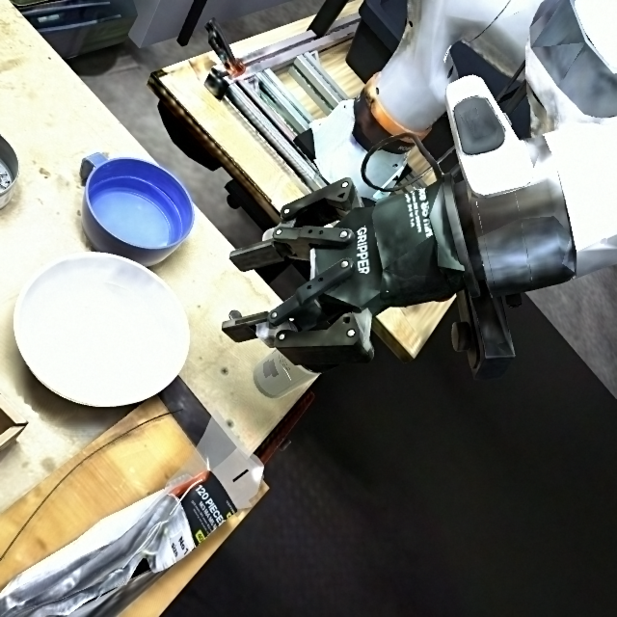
Prompt: is the surface at (301, 73) closer than 2 meters to the camera
Response: yes

Prompt: Depth estimate for the blue bowl at (148, 228), please. [m] Reply in plain English.
Response: The depth of the blue bowl at (148, 228) is 0.573 meters.

Prompt: What's the depth to the translucent container at (271, 368)? [m] Reply in plain English.
Response: The camera's distance to the translucent container at (271, 368) comes out to 0.531 meters.

Prompt: For this photo, is the wooden board at (154, 442) or the plastic package at (53, 583) closer to the camera? Reply in plain English.
Response: Depth-wise, of the wooden board at (154, 442) and the plastic package at (53, 583), the nearer is the plastic package.

